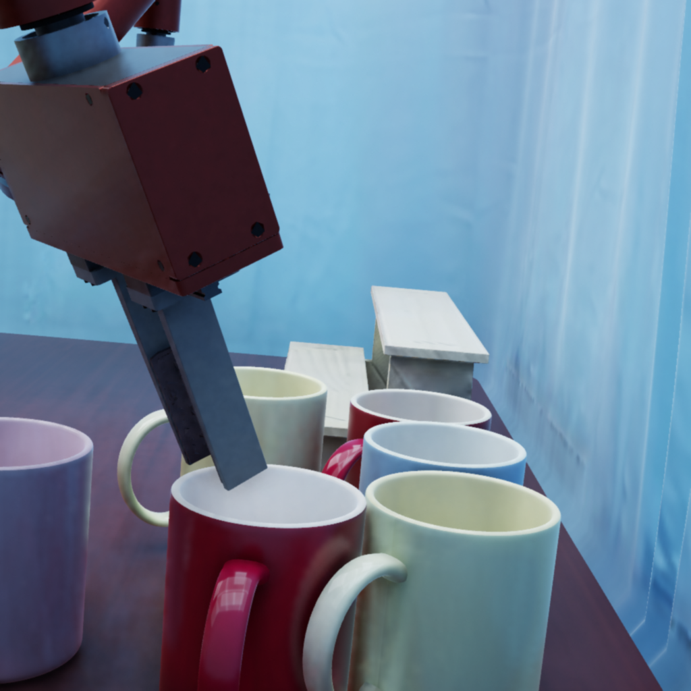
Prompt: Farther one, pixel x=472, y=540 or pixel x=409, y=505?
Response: pixel x=409, y=505

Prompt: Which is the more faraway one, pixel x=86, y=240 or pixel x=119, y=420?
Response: pixel x=119, y=420

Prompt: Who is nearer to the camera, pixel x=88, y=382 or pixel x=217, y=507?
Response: pixel x=217, y=507

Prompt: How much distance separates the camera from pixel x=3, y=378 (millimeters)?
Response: 1021 mm

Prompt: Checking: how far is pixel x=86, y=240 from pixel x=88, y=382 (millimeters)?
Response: 610 mm

